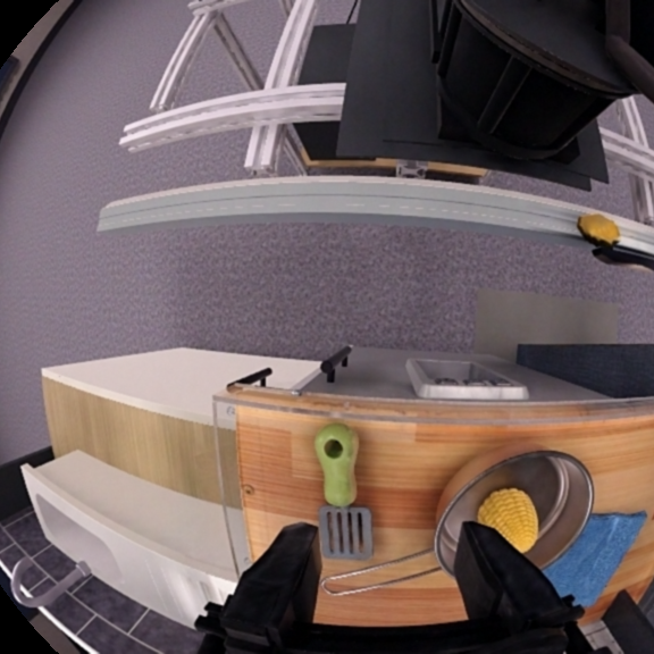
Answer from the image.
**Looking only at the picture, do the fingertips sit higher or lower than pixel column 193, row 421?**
In the picture, the fingertips appear lower than pixel column 193, row 421.

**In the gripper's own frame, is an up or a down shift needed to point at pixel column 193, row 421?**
In the gripper's frame, pointing straight at pixel column 193, row 421 requires the gripper to move down.

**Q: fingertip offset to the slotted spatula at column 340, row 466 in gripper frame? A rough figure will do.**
The move is 2 centimeters to the left, 1 centimeter up and 6 centimeters forward.

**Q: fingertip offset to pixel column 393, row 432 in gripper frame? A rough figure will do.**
The move is 0 centimeters to the right, 2 centimeters up and 7 centimeters forward.

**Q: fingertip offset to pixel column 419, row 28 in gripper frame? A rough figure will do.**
The move is 3 centimeters to the right, 29 centimeters up and 7 centimeters forward.

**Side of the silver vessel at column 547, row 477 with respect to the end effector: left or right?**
Pretty sure it's right.

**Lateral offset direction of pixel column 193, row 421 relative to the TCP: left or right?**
Pixel column 193, row 421? left.

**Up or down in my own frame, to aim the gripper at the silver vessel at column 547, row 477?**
For pointing at the silver vessel at column 547, row 477, the required vertical shift in the tool frame is down.

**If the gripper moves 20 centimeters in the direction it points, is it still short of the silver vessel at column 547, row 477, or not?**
no

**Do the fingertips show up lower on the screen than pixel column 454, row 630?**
No.

